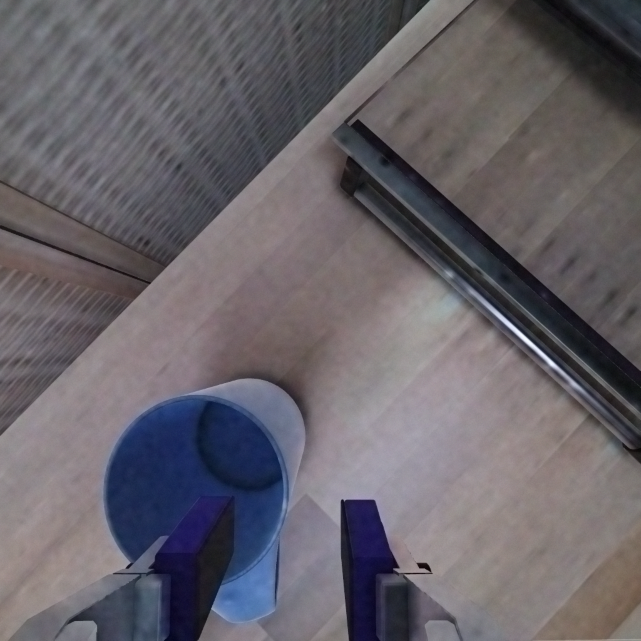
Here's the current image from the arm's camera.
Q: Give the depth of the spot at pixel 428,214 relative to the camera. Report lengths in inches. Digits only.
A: 8.3
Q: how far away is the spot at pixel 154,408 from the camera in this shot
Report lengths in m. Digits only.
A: 0.153
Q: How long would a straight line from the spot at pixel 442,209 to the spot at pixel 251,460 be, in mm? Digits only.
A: 204
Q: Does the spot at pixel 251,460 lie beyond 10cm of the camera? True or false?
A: true
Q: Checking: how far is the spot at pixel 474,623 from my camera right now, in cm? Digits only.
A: 6.6
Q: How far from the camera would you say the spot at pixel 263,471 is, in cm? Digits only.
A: 24.5
